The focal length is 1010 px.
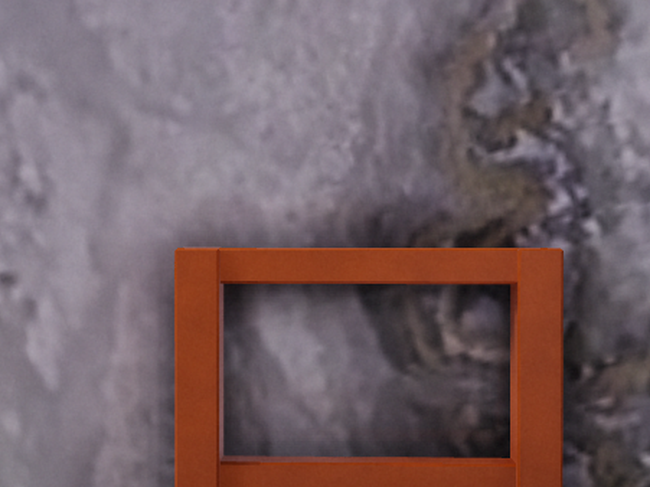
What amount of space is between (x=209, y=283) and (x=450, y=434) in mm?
34

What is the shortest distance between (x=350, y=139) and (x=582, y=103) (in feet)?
0.09

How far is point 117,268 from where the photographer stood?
0.12 meters

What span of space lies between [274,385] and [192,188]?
0.03 meters

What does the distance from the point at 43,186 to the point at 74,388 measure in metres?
0.02

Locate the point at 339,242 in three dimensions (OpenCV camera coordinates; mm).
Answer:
(2, 0, 117)

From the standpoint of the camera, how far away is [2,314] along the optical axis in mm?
118

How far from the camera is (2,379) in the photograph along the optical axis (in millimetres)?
119

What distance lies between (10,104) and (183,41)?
0.84 inches

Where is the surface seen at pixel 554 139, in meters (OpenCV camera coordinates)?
(0.026, -0.012, 0.116)

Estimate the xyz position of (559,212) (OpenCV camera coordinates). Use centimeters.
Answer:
(2.7, -0.4, 11.7)

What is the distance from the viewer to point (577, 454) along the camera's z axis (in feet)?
0.39

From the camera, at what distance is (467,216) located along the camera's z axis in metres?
0.12

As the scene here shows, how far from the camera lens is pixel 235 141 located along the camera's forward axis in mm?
116

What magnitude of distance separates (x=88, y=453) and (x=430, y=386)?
0.136 ft

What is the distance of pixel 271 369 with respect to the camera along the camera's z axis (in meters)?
0.12

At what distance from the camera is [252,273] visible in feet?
0.37

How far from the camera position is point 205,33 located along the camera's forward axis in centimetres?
11.5
